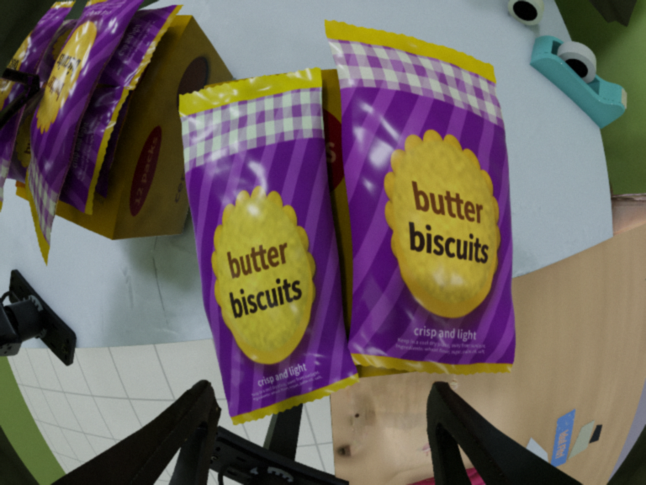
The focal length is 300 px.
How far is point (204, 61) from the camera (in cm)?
23.0
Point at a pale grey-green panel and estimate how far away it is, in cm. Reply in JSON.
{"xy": [576, 449], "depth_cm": 33.5}
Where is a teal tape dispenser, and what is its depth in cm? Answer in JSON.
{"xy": [606, 100], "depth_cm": 25.0}
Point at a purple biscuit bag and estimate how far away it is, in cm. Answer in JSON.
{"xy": [277, 265], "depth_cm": 12.5}
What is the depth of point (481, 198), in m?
0.122
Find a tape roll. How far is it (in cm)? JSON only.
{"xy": [577, 60], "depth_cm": 23.6}
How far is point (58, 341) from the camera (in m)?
0.319
